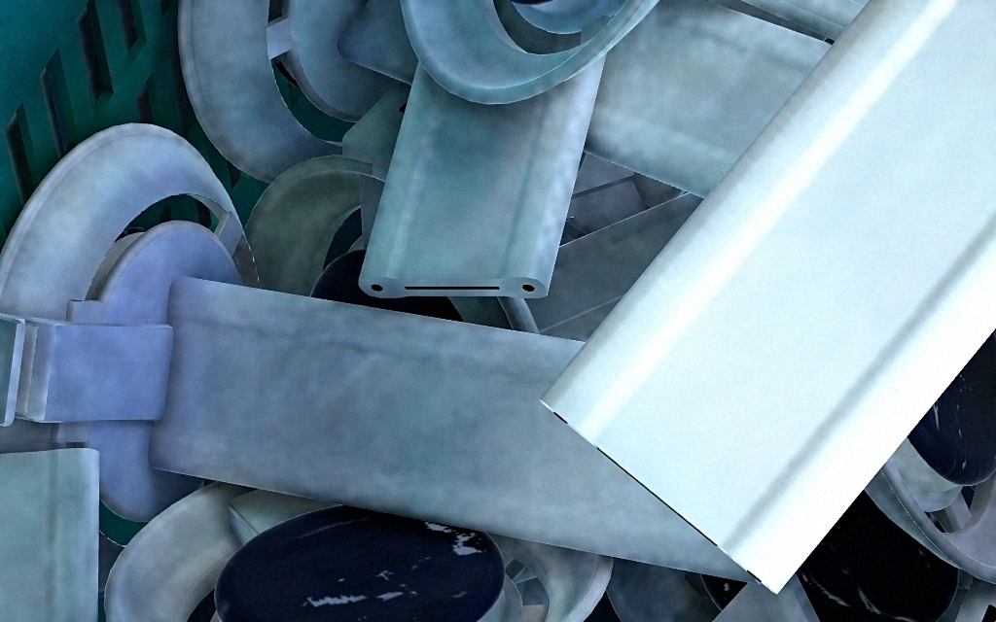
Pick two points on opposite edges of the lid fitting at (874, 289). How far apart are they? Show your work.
Physical span ~ 5.3 cm
Opposite edges: (728, 169), (965, 363)
Apparent span = sqrt((965 - 728)**2 + (363 - 169)**2) = 306 px
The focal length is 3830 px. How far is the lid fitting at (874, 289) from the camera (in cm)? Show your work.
Distance from the camera = focal length * physical span / apparent span = 3830 * 5.3 / 306 = 66.3 cm
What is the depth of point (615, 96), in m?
1.02
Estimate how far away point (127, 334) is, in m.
1.01
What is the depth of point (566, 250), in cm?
113.8
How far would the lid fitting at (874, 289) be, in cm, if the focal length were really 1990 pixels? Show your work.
Distance from the camera = focal length * physical span / apparent span = 1990 * 5.3 / 306 = 34.5 cm
